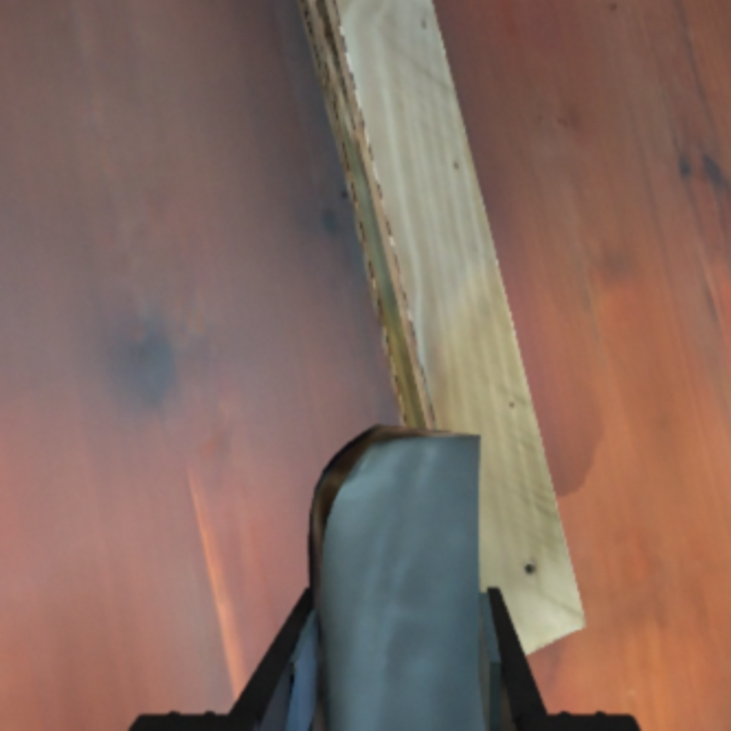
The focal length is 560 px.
Is the pine plank @ column 321, row 9 within a radius of 20 cm around the gripper fingertips? Answer yes or no. no
